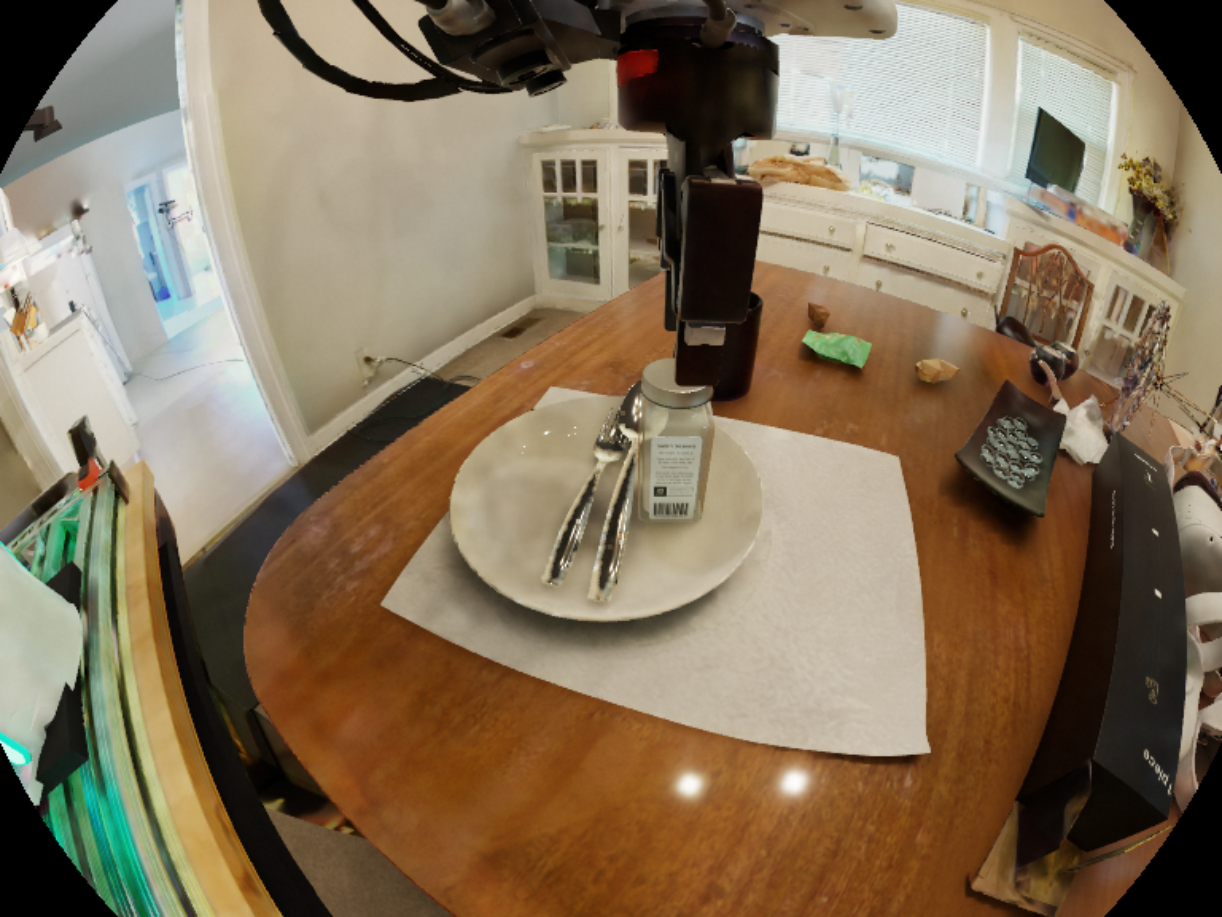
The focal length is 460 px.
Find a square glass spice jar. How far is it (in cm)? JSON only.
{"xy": [669, 475], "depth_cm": 28.9}
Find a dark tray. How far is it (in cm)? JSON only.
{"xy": [1047, 440], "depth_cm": 36.4}
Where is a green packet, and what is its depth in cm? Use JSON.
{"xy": [845, 346], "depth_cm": 50.6}
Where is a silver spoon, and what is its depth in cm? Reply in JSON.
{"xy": [622, 500], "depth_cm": 31.0}
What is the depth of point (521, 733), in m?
0.214
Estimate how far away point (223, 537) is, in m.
1.311
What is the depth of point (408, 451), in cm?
40.1
